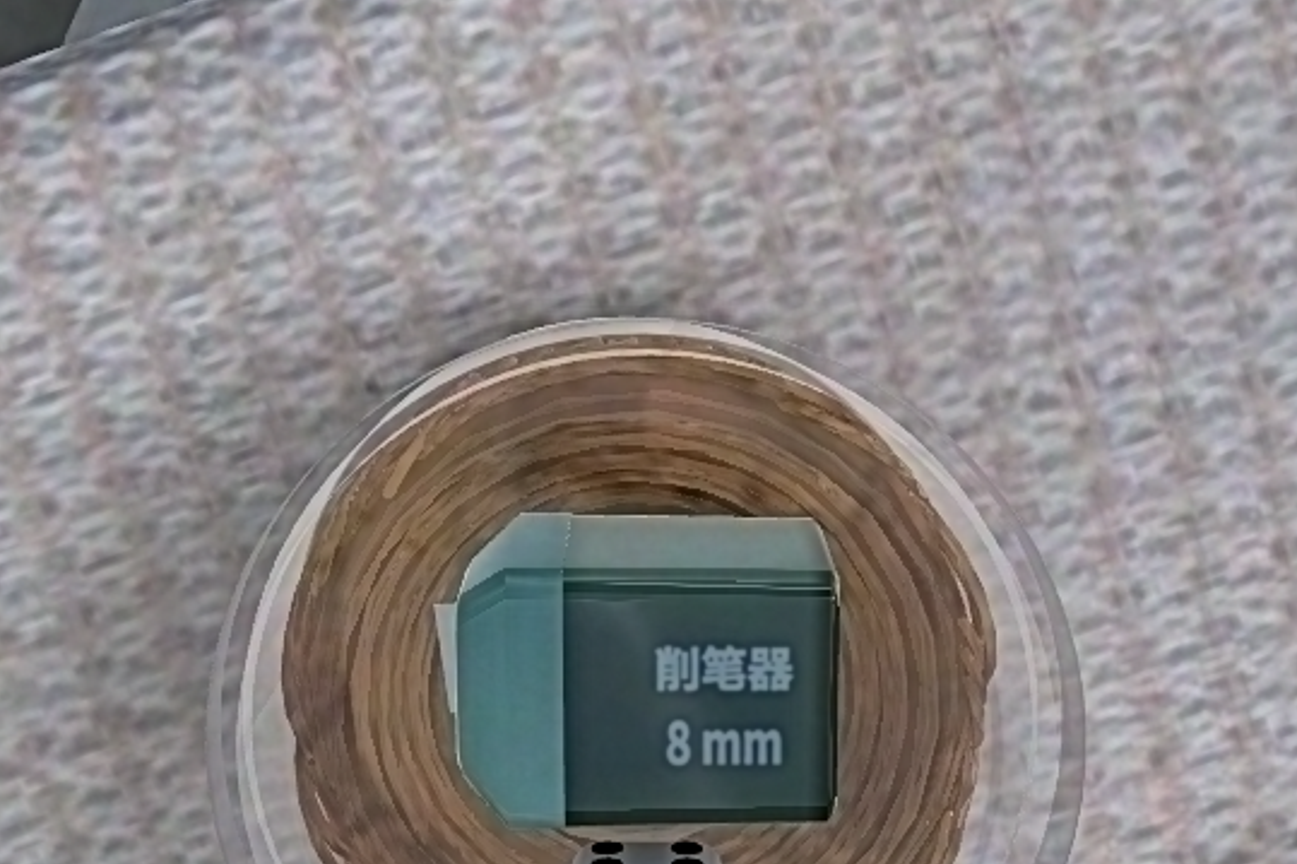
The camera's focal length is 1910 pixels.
<question>What's the depth to the small green box near 667,641? [inches]</question>
<answer>6.5 inches</answer>
<question>How wide is the small green box near 667,641 where the fingers would close on it? [inches]</question>
<answer>0.9 inches</answer>
